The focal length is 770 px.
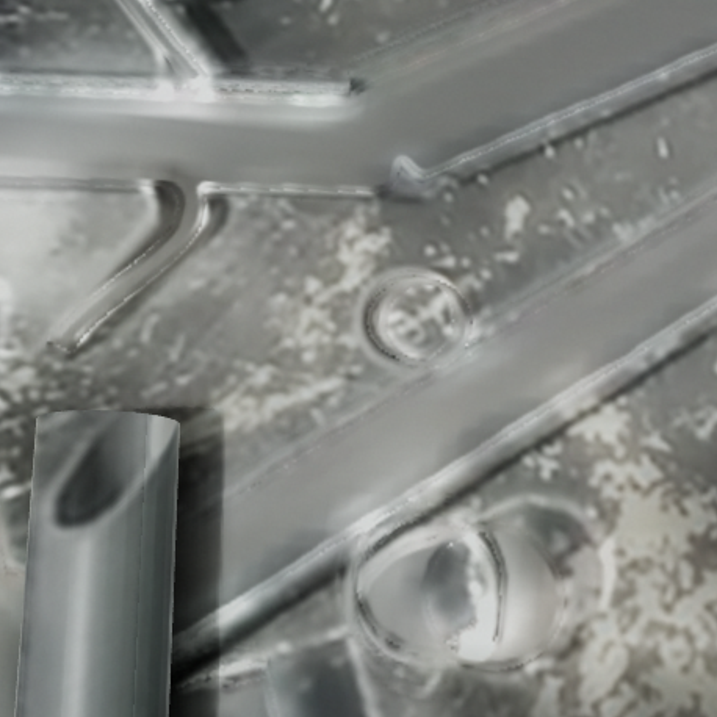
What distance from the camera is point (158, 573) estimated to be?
0.408 ft

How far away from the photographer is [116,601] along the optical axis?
0.12 meters

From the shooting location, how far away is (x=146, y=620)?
12.1 centimetres

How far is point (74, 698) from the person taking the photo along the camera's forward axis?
0.373ft

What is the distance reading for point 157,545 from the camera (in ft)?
0.41

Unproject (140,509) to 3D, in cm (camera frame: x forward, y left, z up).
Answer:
(12.4, 3.4, -2.4)

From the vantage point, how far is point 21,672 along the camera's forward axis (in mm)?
119

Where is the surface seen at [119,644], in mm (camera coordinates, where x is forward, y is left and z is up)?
(117, 36, -44)

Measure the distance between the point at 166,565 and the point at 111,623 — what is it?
13 millimetres

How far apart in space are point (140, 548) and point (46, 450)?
0.02 m

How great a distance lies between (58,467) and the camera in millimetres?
123

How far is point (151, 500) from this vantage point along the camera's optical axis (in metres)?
0.12

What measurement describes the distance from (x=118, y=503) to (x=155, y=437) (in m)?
0.01

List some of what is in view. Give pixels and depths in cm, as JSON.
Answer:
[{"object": "gray pipe", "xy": [93, 476], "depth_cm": 12.2}]
